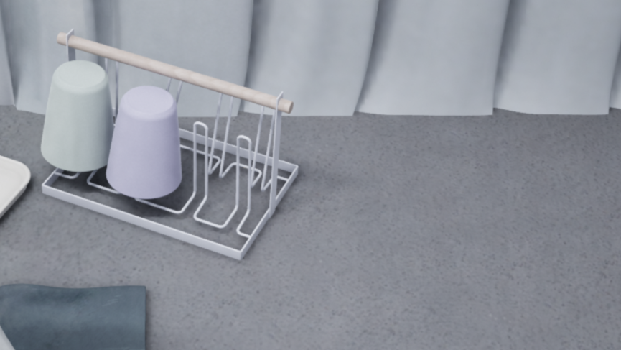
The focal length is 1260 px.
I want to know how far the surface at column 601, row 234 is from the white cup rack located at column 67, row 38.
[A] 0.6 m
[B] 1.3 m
[A]

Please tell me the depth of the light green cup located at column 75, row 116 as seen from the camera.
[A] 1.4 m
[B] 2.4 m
[A]

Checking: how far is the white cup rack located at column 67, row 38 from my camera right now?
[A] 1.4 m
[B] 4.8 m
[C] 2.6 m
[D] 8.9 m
[A]

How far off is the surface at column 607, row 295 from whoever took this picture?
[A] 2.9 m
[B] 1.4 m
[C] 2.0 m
[B]

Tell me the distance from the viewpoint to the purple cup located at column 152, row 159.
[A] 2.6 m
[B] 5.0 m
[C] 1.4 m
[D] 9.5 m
[C]

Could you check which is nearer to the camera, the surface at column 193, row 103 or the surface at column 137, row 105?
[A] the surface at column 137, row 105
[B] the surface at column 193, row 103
[A]

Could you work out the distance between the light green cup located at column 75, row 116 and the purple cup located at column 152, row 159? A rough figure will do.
0.1 m

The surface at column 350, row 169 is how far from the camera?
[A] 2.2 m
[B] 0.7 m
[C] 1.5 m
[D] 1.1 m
[C]

